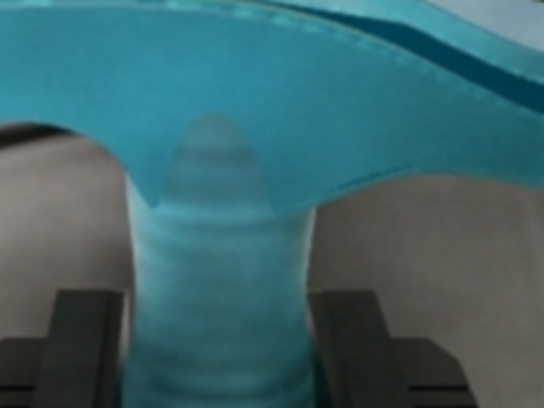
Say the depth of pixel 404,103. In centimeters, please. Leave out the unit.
13.1

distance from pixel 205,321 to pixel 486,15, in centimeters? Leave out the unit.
3.5

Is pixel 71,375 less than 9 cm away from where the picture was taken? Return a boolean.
false

